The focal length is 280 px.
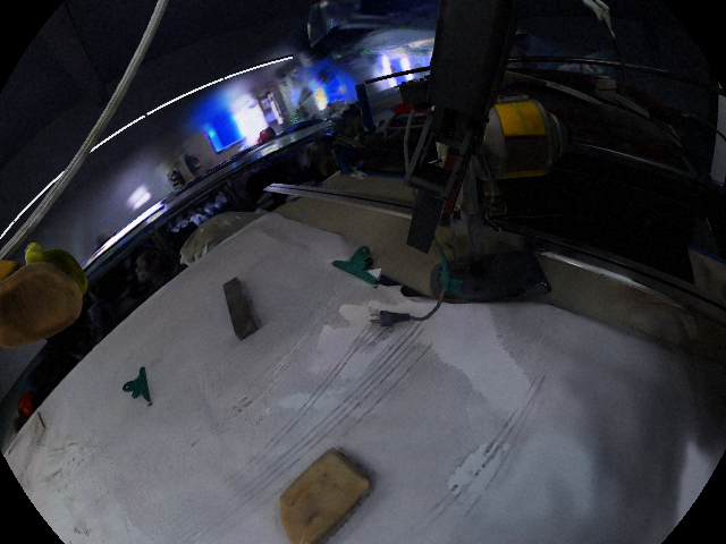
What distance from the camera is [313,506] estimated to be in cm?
23.9

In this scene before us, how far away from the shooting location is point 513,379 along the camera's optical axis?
0.316 metres

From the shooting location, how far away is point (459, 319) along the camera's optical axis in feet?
1.392

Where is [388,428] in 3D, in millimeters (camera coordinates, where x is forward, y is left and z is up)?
(318, -33, -202)

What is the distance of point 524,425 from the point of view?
26.2 centimetres

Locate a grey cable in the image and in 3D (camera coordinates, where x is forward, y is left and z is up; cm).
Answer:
(449,281), at (39.6, -12.8, -1.4)

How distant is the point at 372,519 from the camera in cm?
22.7

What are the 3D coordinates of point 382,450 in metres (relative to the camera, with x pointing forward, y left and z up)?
(0.296, -0.025, -0.222)

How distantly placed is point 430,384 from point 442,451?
9.8cm

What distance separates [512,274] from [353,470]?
403 millimetres

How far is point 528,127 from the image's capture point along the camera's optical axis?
26.4 cm

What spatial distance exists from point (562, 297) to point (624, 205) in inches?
14.75

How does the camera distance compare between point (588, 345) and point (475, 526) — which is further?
point (588, 345)

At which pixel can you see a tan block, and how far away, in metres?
[321, 512], 0.231 metres

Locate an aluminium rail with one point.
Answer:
(616,264)

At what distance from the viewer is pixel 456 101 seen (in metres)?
0.144

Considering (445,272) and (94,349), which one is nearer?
(445,272)

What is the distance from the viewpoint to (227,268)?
2.652ft

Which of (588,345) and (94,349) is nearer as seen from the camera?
(588,345)

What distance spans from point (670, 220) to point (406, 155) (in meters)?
0.682
